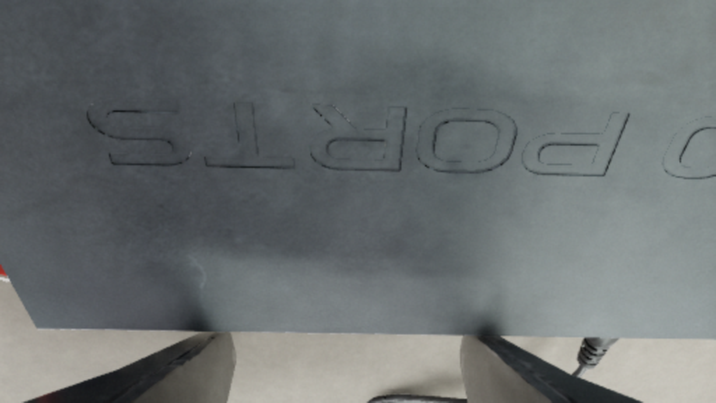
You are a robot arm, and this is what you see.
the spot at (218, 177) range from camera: 8.3 cm
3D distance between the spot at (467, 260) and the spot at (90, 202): 6.7 cm
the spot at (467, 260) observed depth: 9.6 cm
